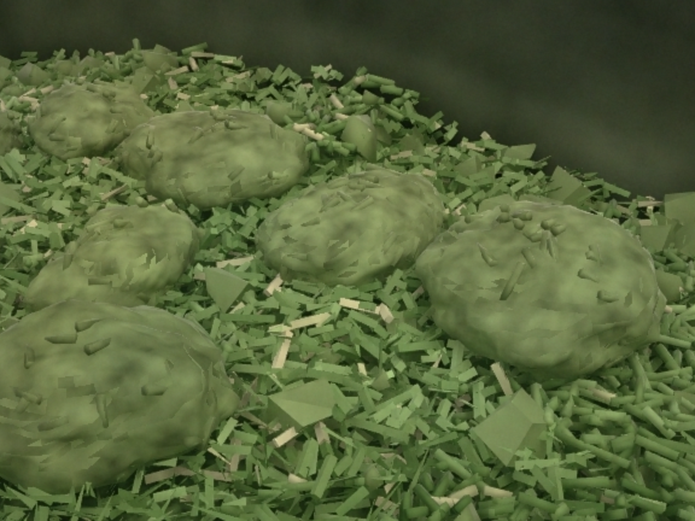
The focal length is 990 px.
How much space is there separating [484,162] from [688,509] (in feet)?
0.359

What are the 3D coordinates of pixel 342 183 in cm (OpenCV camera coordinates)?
(-0.1, -1.7, 21.5)

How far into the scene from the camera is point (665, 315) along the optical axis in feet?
0.634

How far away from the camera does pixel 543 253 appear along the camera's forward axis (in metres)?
0.182

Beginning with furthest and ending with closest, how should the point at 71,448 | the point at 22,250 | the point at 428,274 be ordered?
the point at 22,250 → the point at 428,274 → the point at 71,448

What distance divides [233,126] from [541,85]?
0.244ft

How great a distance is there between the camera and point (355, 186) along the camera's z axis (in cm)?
21.3

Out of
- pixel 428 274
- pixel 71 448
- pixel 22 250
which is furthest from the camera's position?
pixel 22 250

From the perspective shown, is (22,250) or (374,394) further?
(22,250)

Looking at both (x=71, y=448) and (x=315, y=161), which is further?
(x=315, y=161)

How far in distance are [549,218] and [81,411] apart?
92 millimetres

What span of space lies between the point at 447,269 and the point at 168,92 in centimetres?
12.0

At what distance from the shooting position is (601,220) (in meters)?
0.190

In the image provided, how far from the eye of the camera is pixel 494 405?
17.7cm

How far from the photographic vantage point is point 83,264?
0.198 meters

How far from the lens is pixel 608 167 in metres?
0.232

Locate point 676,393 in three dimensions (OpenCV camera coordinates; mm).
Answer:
(59, 24, 176)

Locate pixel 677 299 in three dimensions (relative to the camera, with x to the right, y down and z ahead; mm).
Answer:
(68, 8, 202)

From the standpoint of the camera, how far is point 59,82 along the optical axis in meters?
0.301

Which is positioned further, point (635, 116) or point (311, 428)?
point (635, 116)

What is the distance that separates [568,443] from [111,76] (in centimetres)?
18.0

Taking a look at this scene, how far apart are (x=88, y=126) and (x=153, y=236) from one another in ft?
0.186

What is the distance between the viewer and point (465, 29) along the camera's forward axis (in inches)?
9.63
